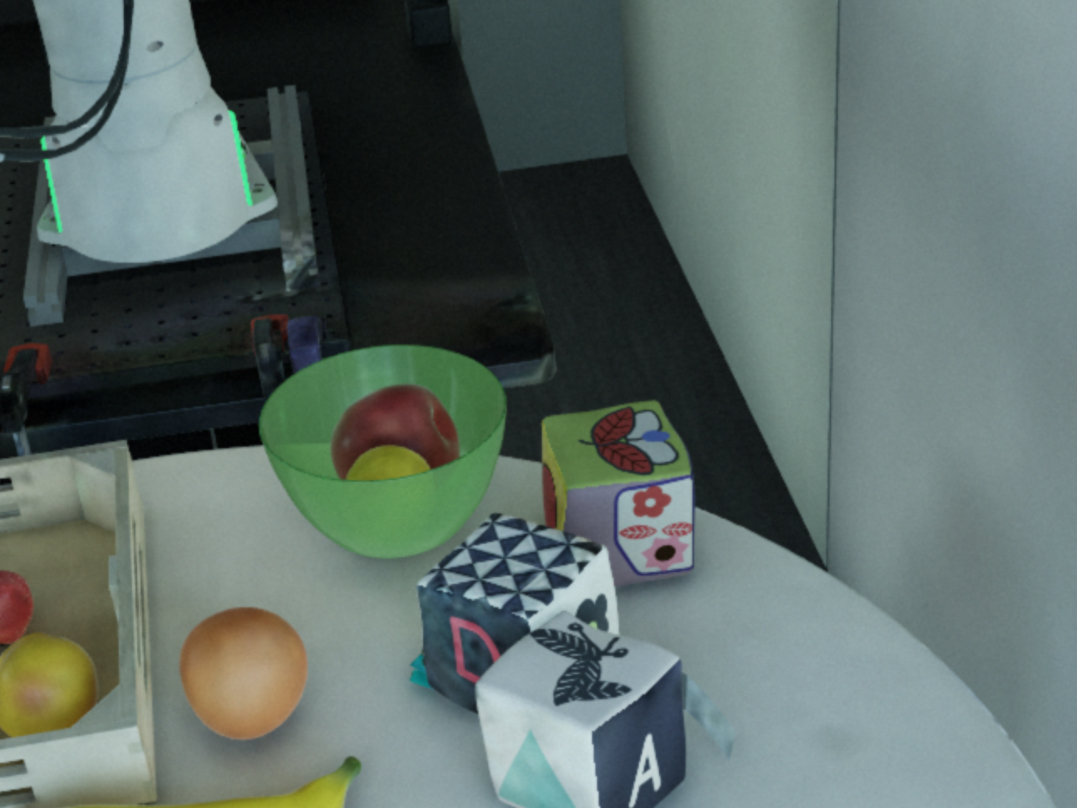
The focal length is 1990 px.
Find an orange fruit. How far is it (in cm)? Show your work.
Pixel: (248, 673)
Edge pixels: (243, 607), (243, 739)
Apparent size = 739 - 607 = 132 px
Actual size ≈ 7.3 cm
Depth = focal length · actual size / apparent size = 1990 · 7.3 / 132 = 110.1 cm
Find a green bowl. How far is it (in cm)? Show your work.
Pixel: (383, 516)
Edge pixels: (265, 451), (499, 451)
Apparent size = 499 - 265 = 234 px
Actual size ≈ 15.0 cm
Depth = focal length · actual size / apparent size = 1990 · 15.0 / 234 = 127.6 cm
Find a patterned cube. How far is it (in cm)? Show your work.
Pixel: (611, 698)
Edge pixels: (497, 796), (679, 657)
Apparent size = √((679 - 497)² + (796 - 657)²) = 229 px
Actual size ≈ 12.5 cm
Depth = focal length · actual size / apparent size = 1990 · 12.5 / 229 = 108.6 cm
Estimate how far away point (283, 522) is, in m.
1.289
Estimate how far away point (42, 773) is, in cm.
106.4
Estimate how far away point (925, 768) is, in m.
1.064
